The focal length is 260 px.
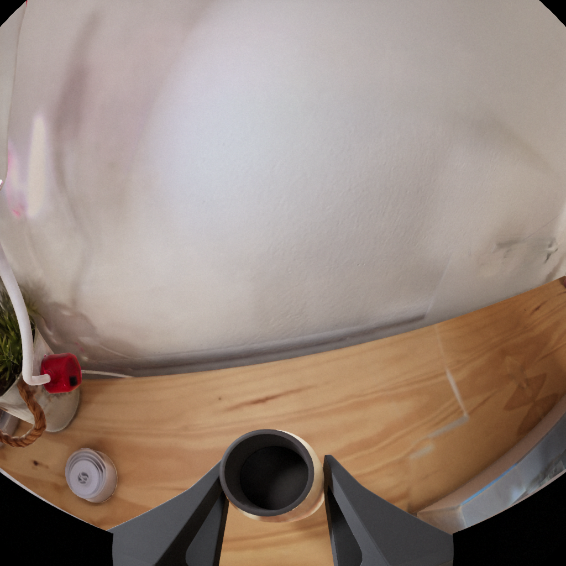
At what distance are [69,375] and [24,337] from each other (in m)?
0.12

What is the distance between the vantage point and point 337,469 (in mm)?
83

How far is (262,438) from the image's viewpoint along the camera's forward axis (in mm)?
94

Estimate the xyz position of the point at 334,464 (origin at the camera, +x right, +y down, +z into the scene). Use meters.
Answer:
(0.021, 0.073, 0.087)

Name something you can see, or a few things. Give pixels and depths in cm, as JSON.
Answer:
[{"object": "cream thread cone", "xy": [262, 473], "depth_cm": 9.7}]

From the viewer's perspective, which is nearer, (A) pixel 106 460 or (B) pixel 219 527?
(B) pixel 219 527

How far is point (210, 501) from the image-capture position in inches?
2.66

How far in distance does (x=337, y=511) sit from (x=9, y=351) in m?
0.28

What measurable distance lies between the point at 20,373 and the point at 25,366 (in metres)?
0.08

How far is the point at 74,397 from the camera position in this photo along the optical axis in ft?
0.76

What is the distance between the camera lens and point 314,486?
79 millimetres

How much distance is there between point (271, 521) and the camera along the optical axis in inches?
2.78

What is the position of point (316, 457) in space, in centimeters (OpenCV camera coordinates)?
(1.4, 7.1, 8.9)

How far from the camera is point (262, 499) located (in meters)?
0.09

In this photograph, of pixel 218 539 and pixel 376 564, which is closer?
pixel 376 564

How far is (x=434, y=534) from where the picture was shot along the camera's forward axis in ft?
0.11

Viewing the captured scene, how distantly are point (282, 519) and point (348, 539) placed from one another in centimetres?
2.8
